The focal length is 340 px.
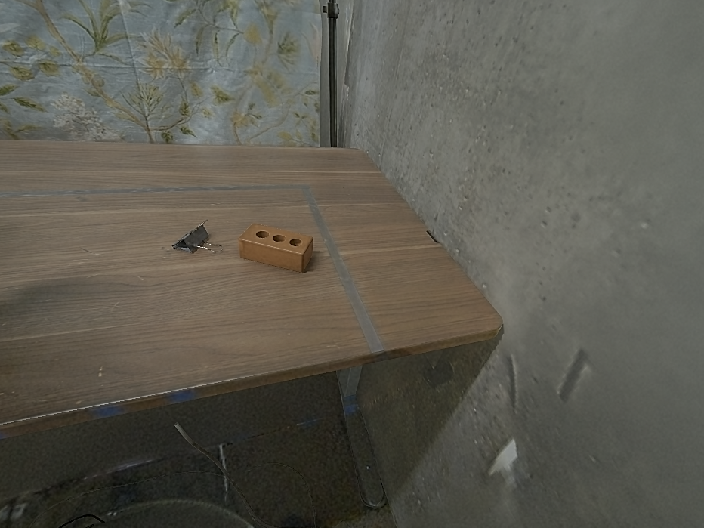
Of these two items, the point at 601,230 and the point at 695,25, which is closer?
the point at 695,25

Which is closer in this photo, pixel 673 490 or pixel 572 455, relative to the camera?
pixel 673 490

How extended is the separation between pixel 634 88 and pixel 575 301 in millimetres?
239

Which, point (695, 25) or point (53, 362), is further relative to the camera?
point (53, 362)

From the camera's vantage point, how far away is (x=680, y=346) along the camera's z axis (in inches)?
12.24

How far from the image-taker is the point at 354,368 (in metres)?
1.20

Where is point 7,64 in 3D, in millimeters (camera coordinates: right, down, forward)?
(-681, -396, 696)

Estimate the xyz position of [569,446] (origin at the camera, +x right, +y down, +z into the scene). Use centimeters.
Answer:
(28.6, 23.9, 43.5)

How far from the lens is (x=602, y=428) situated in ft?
1.28

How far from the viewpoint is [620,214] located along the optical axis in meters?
0.35

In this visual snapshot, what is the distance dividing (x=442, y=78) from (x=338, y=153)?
16.43 inches

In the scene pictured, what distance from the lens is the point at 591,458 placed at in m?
0.41

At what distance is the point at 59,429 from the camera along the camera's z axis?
1147 millimetres

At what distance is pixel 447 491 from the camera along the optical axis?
73.0 cm

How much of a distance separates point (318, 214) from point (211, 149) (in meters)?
0.41

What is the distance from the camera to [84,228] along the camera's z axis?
58.2cm

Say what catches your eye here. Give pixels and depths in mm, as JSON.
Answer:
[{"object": "binder clip", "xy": [198, 238], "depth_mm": 578}, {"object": "brown block", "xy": [250, 245], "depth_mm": 548}]

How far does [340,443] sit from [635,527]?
97.3 centimetres
